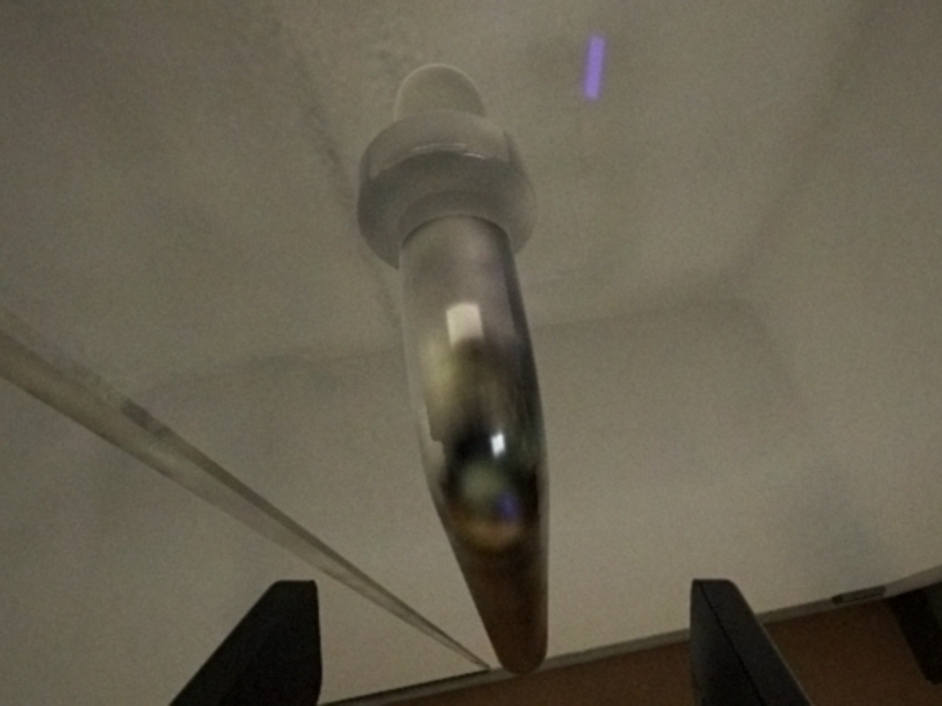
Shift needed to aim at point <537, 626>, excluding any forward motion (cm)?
0.5 to the right, 3.8 down
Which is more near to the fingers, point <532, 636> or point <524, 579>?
point <524, 579>
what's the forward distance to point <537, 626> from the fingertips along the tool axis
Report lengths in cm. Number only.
5.5
